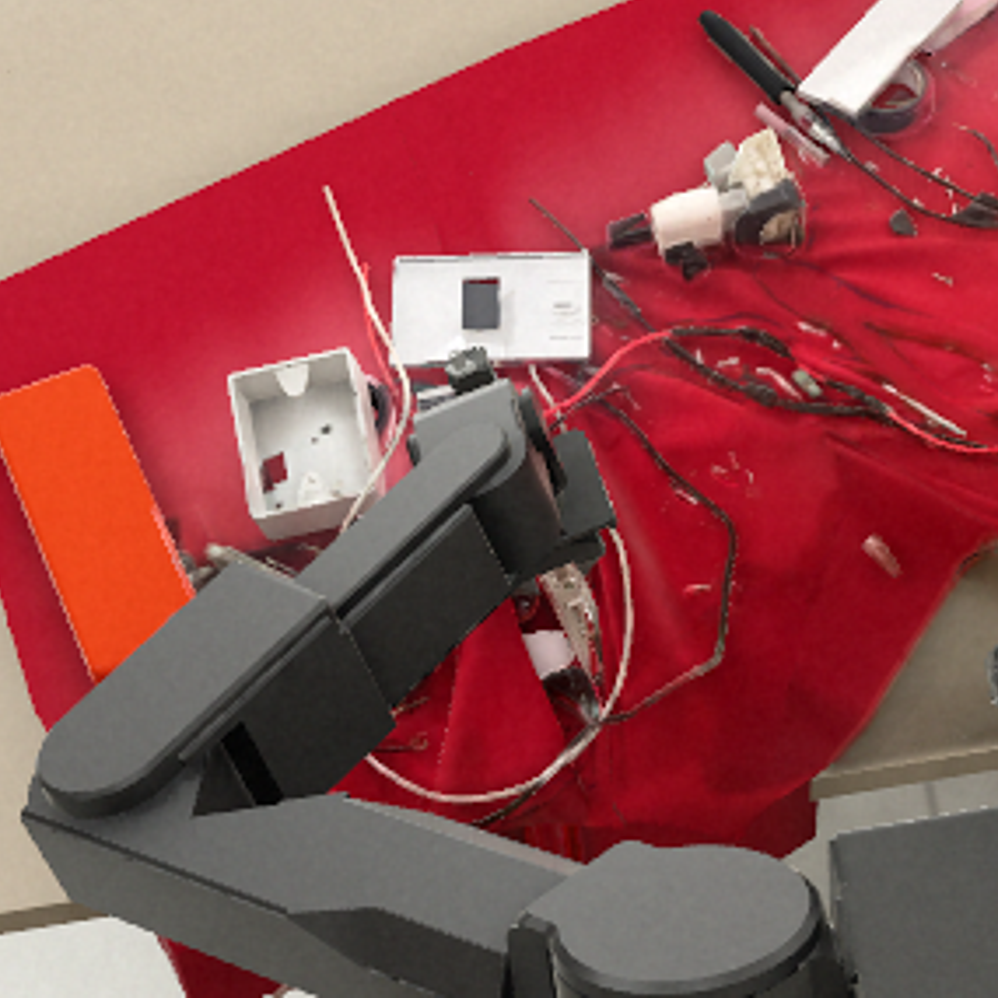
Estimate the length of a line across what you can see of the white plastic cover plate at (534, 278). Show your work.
Real span ≈ 12.5 cm
Opposite edges: (392, 309), (587, 309)
Apparent span = 587 - 392 = 195 px
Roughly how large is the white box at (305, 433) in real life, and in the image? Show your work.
Real span ≈ 10.5 cm
Opposite edges: (291, 360), (324, 528)
Apparent span = √((324 - 291)² + (528 - 360)²) = 171 px
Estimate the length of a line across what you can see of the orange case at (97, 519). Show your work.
Real span ≈ 7.5 cm
Opposite edges: (39, 543), (153, 497)
Apparent span = √((153 - 39)² + (543 - 497)²) = 123 px
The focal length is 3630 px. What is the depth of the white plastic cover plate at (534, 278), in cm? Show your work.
Depth = focal length × real span / apparent span = 3630 × 12.5 / 195 = 232.7 cm
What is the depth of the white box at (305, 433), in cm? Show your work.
Depth = focal length × real span / apparent span = 3630 × 10.5 / 171 = 222.9 cm
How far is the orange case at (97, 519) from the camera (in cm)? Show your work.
Depth = focal length × real span / apparent span = 3630 × 7.5 / 123 = 221.3 cm
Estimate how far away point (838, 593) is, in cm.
219.5
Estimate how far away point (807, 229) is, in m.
2.37
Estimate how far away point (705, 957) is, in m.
1.56
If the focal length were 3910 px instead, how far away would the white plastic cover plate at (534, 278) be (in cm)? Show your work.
Depth = focal length × real span / apparent span = 3910 × 12.5 / 195 = 250.6 cm
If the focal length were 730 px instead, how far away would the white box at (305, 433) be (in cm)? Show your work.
Depth = focal length × real span / apparent span = 730 × 10.5 / 171 = 44.8 cm
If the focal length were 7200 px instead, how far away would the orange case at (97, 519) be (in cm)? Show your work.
Depth = focal length × real span / apparent span = 7200 × 7.5 / 123 = 439.0 cm
